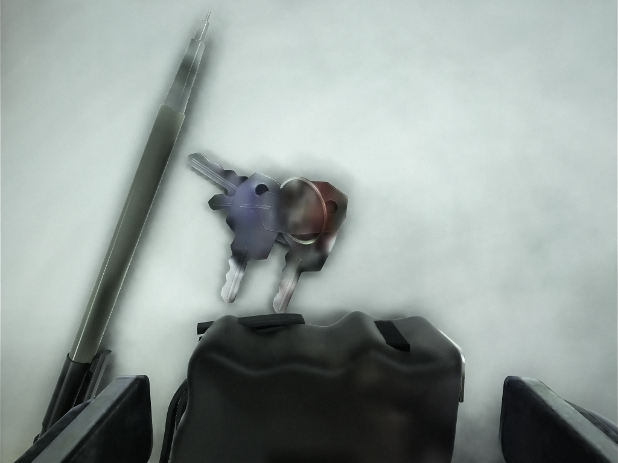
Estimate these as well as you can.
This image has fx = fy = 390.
In this image, is pixel <142, 336> over 0.091 m away from the camera?
yes
Quick check: how far is pixel <101, 347> from pixel <142, 336>? (in m) Number only.
0.014
Estimate how far from the lens pixel <495, 295> is. (in m) Number only.
0.120
Estimate, in the real 3D scene, the distance from pixel <570, 171> to pixel <611, 122>. (in m) Number only.
0.018
How far does the camera sit from pixel <101, 347>? (in m) Number only.
0.123
Quick one: depth of pixel <377, 128>? (in m) Number only.
0.115
